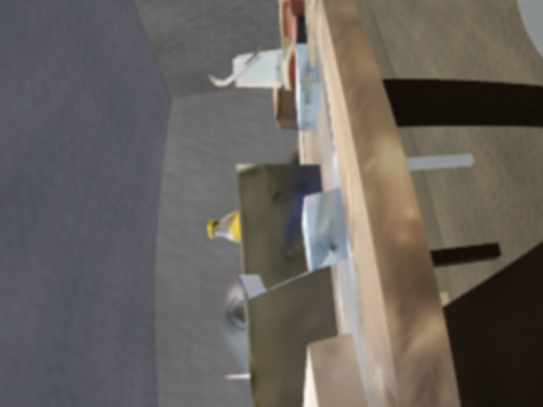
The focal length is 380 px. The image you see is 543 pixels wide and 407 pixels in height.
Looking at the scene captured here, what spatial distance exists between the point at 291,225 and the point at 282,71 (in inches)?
9.17

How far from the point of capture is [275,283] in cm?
39.3

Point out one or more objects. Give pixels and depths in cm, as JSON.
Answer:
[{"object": "blue white box", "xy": [320, 207], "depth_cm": 25.2}]

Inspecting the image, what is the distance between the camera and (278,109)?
56.1 cm

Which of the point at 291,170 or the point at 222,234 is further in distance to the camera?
the point at 222,234

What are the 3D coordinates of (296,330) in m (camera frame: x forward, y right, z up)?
(0.382, 0.025, -0.134)

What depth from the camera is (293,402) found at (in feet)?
1.190

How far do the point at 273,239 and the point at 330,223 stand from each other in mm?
158

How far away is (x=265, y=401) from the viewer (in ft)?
1.191

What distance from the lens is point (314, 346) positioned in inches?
4.95

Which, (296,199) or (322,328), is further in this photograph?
(296,199)

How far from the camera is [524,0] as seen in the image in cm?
39.0

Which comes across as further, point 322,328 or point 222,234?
point 222,234

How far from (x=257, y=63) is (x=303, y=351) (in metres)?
0.379

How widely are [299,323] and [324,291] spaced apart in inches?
1.72

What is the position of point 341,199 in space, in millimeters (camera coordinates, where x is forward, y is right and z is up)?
(256, 48, 3)

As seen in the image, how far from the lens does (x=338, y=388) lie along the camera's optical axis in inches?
4.45

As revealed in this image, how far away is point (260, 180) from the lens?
16.33 inches
